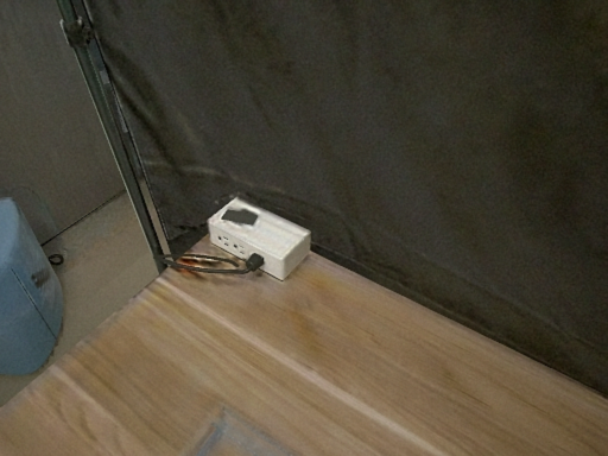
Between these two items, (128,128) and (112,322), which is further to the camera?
(128,128)

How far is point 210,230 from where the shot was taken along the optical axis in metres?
0.700

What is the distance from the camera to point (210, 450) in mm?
503

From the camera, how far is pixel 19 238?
140.0 cm

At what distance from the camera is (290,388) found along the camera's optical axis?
1.819 feet

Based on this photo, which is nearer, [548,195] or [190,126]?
[548,195]

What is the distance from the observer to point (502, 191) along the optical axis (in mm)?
465

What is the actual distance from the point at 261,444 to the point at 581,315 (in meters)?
0.366

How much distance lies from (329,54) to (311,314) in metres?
0.331

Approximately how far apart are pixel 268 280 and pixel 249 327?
3.18 inches

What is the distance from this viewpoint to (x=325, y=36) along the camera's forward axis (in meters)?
0.456

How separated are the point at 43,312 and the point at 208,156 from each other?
1118 mm

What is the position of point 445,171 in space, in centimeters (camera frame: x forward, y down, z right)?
(49.0, -5.8, 14.7)

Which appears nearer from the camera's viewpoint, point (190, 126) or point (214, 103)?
point (214, 103)

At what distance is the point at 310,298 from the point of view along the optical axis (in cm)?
65.0

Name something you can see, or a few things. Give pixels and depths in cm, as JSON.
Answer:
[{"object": "white power strip box", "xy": [264, 249], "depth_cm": 65.0}]

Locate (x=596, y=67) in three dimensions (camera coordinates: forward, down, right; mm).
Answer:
(351, -120, 217)

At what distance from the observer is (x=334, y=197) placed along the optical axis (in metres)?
0.647
